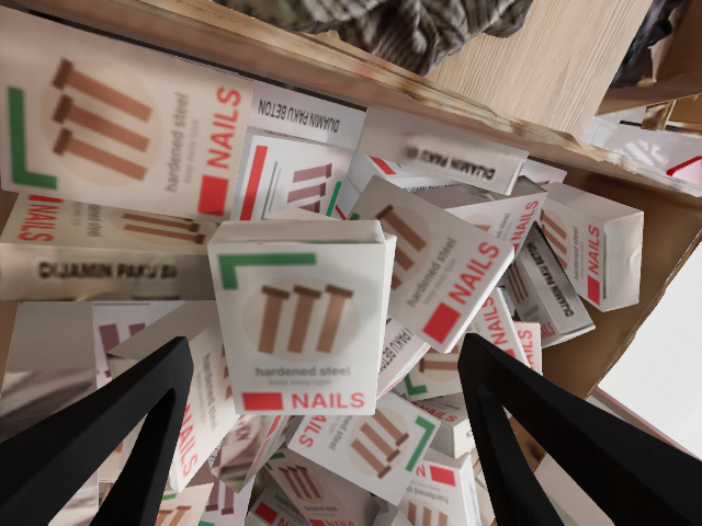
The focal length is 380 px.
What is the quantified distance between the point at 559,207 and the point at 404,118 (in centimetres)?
14.8

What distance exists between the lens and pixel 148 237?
0.521 feet

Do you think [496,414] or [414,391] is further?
[414,391]

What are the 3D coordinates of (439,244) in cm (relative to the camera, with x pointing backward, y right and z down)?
(-21.1, 4.8, -1.0)

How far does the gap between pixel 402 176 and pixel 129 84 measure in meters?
0.166

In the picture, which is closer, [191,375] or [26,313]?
[191,375]

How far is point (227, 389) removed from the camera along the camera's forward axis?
0.185m

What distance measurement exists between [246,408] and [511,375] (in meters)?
0.133

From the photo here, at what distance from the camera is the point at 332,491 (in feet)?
0.955

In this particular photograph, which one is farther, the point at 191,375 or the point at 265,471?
the point at 265,471

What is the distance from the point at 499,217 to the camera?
0.272 m

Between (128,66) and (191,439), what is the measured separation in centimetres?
15.7

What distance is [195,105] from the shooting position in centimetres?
15.7

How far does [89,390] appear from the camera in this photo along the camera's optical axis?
0.383ft

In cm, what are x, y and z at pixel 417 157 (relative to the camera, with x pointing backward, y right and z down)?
(-21.6, 3.7, -6.0)

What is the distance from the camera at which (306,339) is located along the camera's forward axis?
6.34 inches

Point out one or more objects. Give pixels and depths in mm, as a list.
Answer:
- small white box (274, 299): 151 mm

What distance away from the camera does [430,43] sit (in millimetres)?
317
